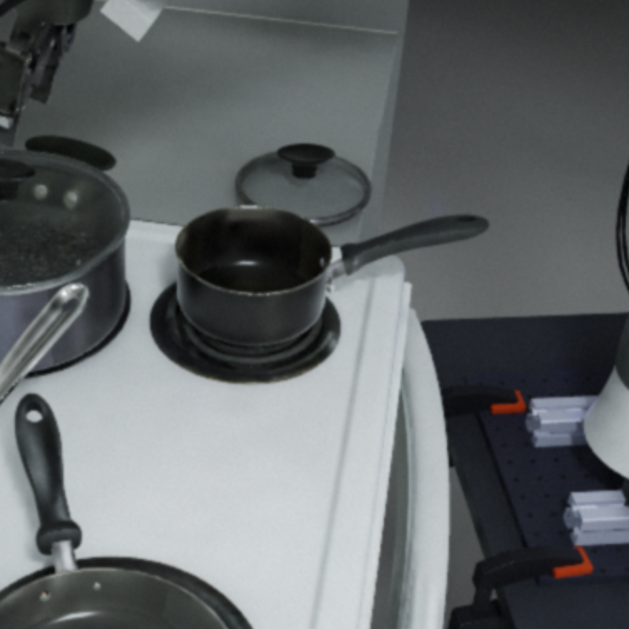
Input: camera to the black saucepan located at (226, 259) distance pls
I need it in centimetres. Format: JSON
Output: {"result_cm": 125.0}
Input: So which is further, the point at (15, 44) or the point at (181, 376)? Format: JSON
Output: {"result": "point at (181, 376)"}
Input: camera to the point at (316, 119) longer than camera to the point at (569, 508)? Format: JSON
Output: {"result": true}
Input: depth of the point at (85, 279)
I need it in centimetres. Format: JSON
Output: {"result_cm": 107.4}
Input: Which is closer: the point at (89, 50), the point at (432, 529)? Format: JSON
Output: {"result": "point at (432, 529)"}
